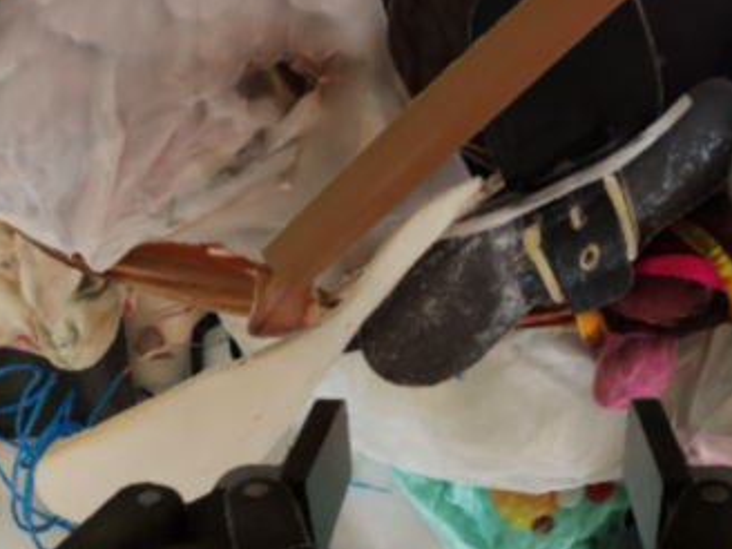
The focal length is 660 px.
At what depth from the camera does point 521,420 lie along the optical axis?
1.240 ft

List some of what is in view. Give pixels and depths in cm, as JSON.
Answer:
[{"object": "wicker basket", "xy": [554, 14], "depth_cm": 13.9}, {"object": "pink rounded block", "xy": [648, 355], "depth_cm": 30.3}]

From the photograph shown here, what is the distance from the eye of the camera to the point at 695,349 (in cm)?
37.8

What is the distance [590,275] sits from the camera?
11.09 inches

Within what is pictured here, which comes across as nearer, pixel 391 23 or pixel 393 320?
pixel 391 23

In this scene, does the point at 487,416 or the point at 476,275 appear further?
the point at 487,416

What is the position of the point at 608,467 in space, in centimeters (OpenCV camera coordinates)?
(15.0, 12.6, 39.2)

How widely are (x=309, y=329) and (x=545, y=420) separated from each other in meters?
0.218

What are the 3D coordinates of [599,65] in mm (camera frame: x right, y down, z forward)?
(100, -91, 265)

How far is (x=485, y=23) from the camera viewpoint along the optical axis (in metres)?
0.253

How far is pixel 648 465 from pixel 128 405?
0.440 m

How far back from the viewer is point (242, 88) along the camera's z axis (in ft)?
0.849

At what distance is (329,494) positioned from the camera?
0.434 ft

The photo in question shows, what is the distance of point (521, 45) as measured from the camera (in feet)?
0.469

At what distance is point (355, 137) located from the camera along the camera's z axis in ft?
0.914

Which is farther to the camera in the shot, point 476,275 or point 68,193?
point 476,275

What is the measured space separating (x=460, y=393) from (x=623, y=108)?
0.594 ft

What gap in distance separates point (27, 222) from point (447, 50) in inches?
7.23
